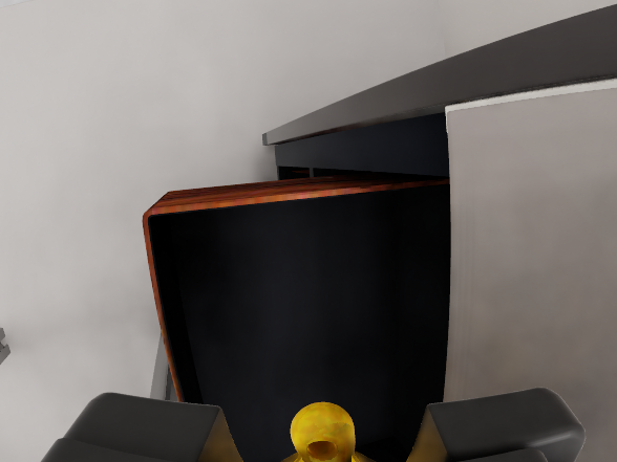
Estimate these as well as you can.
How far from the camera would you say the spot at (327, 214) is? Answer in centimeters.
32.1

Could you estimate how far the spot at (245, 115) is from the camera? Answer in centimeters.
45.5

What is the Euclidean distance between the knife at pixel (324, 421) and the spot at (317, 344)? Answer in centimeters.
22.1

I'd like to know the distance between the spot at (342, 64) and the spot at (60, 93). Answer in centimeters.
36.6

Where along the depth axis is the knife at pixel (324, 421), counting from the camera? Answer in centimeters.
12.2

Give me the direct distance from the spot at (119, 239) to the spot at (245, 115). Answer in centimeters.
21.8

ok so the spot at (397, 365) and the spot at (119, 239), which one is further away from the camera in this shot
spot at (119, 239)

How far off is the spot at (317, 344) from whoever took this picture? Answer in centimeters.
34.0

